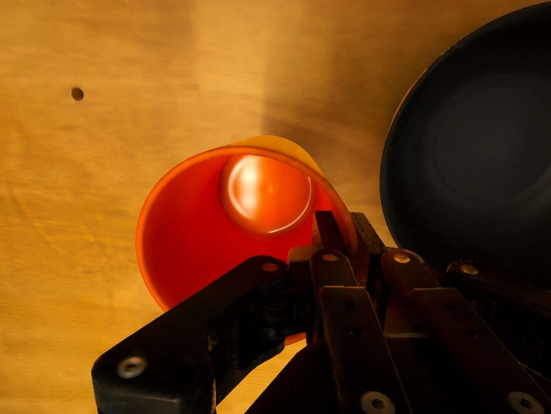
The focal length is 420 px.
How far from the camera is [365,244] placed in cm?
13.8

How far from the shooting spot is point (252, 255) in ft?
0.686

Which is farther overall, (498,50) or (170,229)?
(498,50)

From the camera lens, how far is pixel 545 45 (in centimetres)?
24.4

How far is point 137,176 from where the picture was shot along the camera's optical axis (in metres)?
0.319

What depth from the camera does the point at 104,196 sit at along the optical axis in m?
0.328

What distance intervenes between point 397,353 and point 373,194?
22.8cm

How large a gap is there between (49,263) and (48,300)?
0.040 meters

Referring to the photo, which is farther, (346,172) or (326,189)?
(346,172)

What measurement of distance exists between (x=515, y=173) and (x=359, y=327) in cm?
25.5

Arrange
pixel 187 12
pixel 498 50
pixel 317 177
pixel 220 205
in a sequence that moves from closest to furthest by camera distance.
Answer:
pixel 317 177 → pixel 220 205 → pixel 498 50 → pixel 187 12

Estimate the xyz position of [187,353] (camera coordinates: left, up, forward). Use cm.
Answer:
(1.8, -2.9, 8.4)

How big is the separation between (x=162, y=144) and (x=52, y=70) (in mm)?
90

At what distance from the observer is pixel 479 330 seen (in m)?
0.088

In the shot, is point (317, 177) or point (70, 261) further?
point (70, 261)

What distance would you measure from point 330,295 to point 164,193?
75mm

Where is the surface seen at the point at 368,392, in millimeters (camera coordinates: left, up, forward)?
(-16, -32, 72)

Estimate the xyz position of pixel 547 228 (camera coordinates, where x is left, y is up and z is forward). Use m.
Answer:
(-0.186, -0.015, 0.286)

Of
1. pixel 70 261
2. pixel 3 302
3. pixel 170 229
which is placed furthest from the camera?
pixel 3 302

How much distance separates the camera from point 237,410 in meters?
0.404

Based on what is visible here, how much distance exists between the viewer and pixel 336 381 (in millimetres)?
76

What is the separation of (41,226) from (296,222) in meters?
0.237

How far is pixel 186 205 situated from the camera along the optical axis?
0.180 metres
